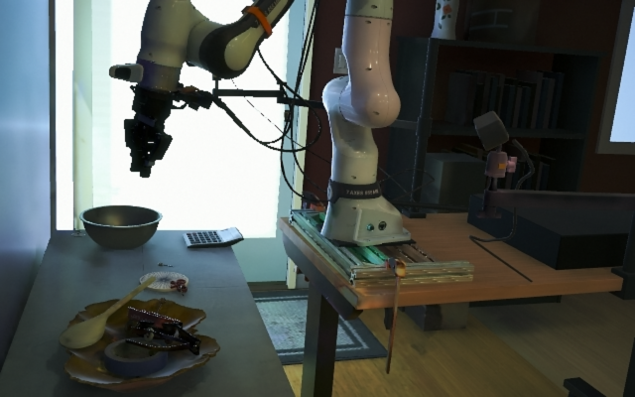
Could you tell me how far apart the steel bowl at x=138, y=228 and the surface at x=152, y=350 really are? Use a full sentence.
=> The estimated distance from the surface at x=152, y=350 to the steel bowl at x=138, y=228 is 0.56 metres.
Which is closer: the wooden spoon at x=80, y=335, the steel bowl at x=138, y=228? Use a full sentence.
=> Comparing how far the wooden spoon at x=80, y=335 and the steel bowl at x=138, y=228 are from the camera, the nearer is the wooden spoon.
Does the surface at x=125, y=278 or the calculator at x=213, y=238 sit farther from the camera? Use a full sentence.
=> Of the surface at x=125, y=278 and the calculator at x=213, y=238, the one sitting further away is the calculator at x=213, y=238.
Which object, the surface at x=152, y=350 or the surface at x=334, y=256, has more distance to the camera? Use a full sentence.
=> Of the surface at x=152, y=350 and the surface at x=334, y=256, the more distant from the viewpoint is the surface at x=334, y=256.
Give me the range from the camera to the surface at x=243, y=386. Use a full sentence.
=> The z-distance from the camera to the surface at x=243, y=386 is 1.08 metres.
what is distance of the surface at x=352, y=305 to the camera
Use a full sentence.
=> From where the picture was taken, the surface at x=352, y=305 is about 1.45 metres away.
